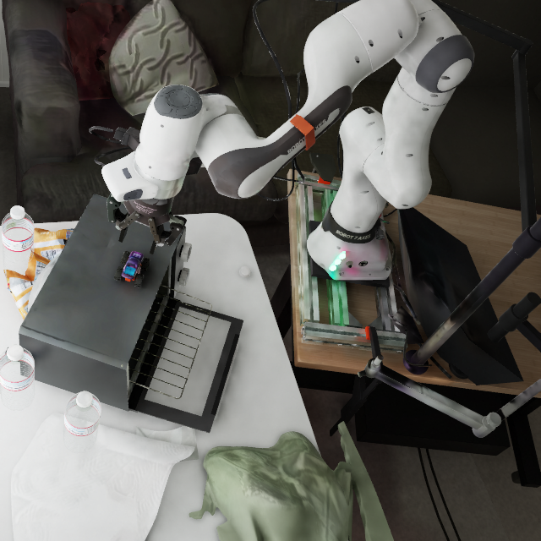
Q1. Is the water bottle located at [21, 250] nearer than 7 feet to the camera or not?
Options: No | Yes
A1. Yes

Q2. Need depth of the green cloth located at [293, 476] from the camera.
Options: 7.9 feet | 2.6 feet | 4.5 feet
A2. 4.5 feet

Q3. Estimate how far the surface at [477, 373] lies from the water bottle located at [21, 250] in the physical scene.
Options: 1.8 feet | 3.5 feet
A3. 3.5 feet

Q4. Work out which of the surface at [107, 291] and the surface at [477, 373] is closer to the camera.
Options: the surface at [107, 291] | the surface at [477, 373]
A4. the surface at [107, 291]

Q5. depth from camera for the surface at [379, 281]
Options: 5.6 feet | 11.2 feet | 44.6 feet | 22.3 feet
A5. 5.6 feet

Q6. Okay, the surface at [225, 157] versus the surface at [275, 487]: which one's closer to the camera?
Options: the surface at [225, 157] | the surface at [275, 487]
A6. the surface at [225, 157]

